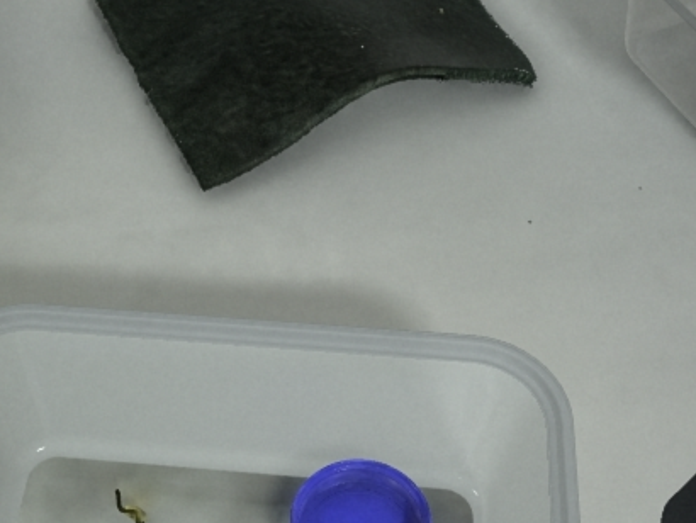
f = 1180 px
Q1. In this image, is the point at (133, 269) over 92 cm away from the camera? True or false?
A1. False.

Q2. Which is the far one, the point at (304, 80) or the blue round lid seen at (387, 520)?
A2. The point at (304, 80).

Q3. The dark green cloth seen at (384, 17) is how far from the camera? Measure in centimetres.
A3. 46.9 cm.

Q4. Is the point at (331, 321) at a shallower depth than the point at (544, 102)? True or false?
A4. True.

